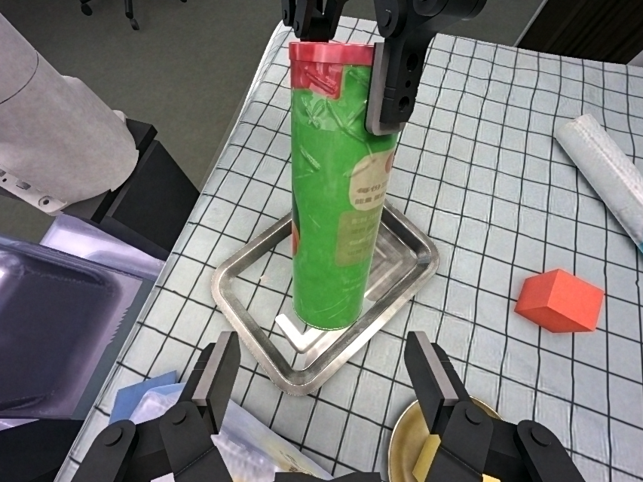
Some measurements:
Which is closer: the green can located at (346,208), the red-orange block located at (579,309)?
=> green can
What distance separates pixel (164,287) from the camera in millimetres? Digits only.
=> 335
what depth is the metal tray located at (399,278) at
(in millimetres) Digits only.
=> 346
Pixel (625,331) and pixel (303,67): which is further from the camera?
=> pixel (625,331)
Looking at this photo, what's the depth of pixel (5,186) in millimetres? Digits only.
=> 367
